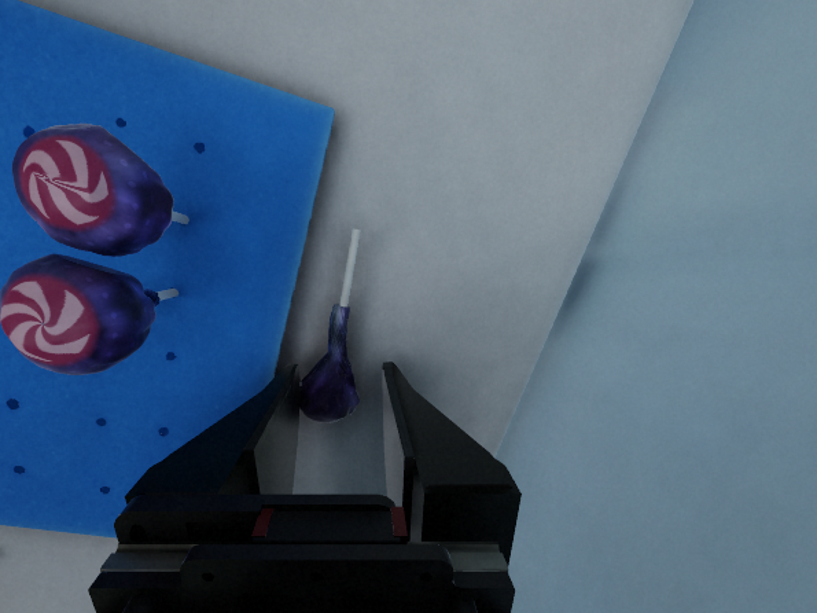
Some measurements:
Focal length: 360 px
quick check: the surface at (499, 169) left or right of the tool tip Right.
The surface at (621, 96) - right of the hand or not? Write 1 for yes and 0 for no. 1
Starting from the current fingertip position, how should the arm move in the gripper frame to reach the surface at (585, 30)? It's 3.9 inches to the right, 5.7 inches up and 1.5 inches forward.
